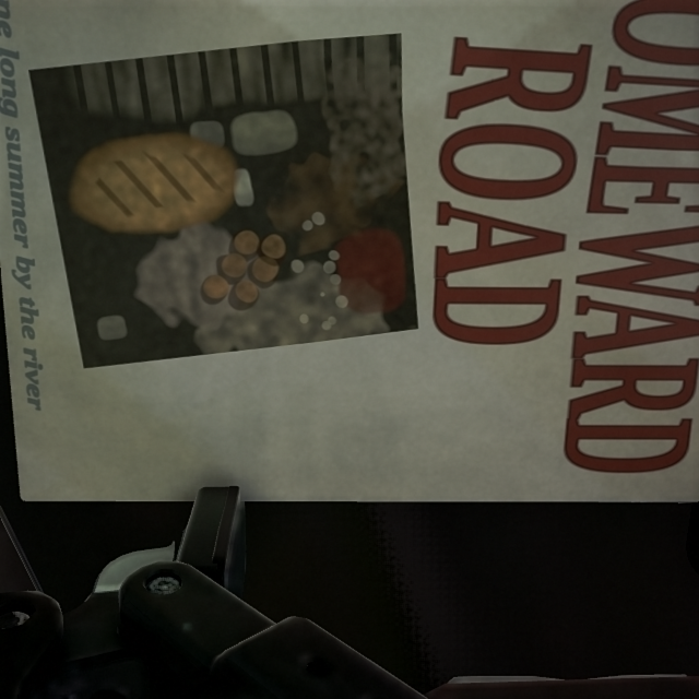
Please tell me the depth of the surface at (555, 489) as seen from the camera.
about 142 millimetres
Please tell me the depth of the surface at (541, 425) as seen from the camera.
about 140 millimetres
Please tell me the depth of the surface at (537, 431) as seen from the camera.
about 140 millimetres
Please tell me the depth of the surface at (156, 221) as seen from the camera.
about 130 millimetres
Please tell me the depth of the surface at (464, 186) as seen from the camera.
about 131 millimetres
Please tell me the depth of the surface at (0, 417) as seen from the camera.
about 188 millimetres
